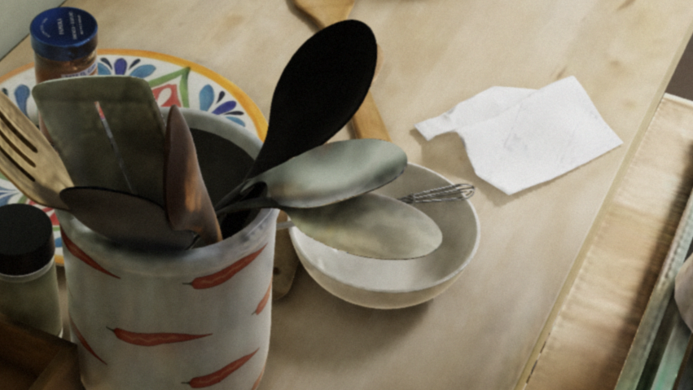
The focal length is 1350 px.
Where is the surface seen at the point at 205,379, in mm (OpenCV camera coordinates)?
(-92, 121, 881)

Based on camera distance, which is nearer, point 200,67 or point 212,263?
point 212,263

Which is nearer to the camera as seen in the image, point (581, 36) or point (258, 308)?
point (258, 308)

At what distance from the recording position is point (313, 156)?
2.657ft

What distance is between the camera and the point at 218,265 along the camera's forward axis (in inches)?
31.82

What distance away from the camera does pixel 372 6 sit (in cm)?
130.0

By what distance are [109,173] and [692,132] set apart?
703 millimetres

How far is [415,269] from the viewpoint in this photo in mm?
1037

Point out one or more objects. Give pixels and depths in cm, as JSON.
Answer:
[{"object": "wooden turner", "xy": [315, 1], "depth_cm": 128.6}, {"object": "serving spoon", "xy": [360, 227], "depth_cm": 75.2}, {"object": "slotted wooden spoon", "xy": [27, 158], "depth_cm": 79.2}, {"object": "crumpled tissue", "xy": [525, 145], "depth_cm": 114.9}, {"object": "white utensil crock", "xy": [125, 314], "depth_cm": 83.6}, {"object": "black cooking spoon", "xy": [335, 88], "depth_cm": 82.7}]

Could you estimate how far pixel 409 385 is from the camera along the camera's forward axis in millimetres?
962

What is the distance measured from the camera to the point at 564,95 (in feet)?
3.85

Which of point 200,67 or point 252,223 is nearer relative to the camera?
point 252,223

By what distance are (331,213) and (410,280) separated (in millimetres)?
275

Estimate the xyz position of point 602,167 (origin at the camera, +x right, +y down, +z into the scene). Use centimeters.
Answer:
(21.8, -2.4, 115.2)

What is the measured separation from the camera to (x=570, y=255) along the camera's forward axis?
42.17 inches

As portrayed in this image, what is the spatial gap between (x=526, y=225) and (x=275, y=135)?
31.8cm

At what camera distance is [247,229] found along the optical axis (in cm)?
81.6

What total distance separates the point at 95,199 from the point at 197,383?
20.2cm
